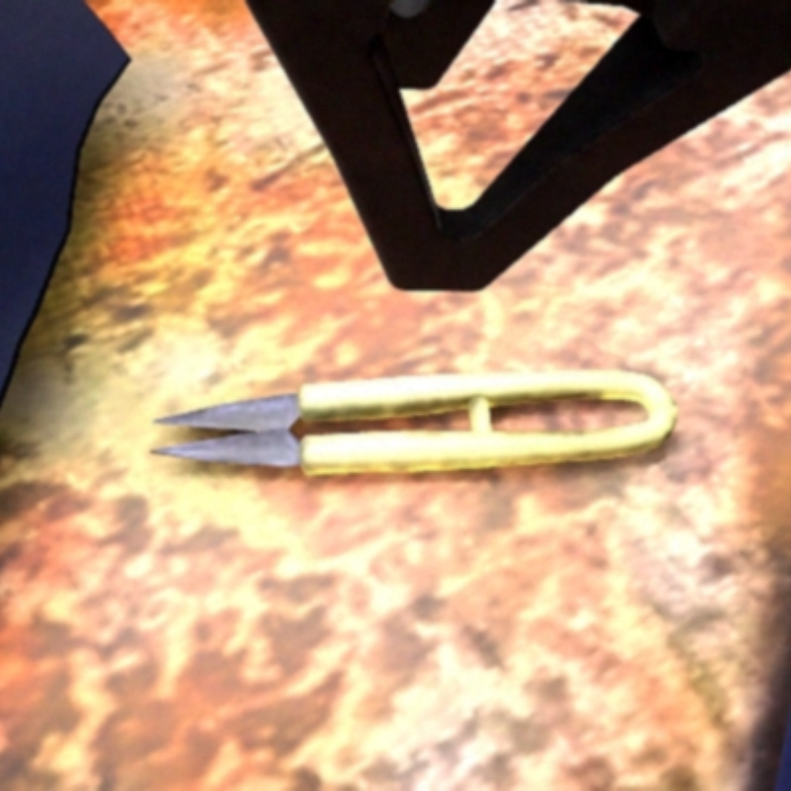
real length of the yellow handled thread snips (inches): 3
